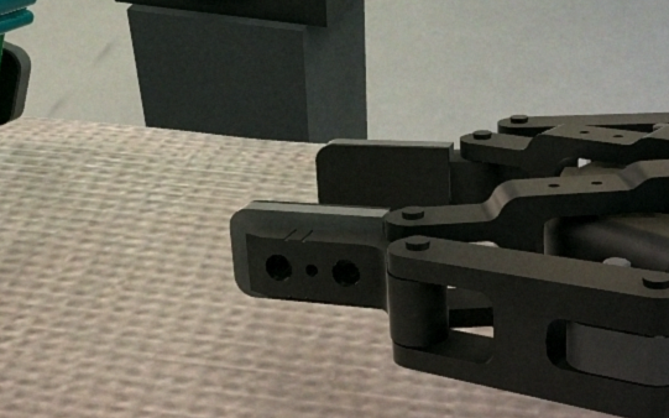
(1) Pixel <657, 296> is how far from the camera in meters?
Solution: 0.189 m
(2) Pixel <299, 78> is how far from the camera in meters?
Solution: 0.808 m
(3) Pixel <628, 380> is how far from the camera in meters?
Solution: 0.195 m
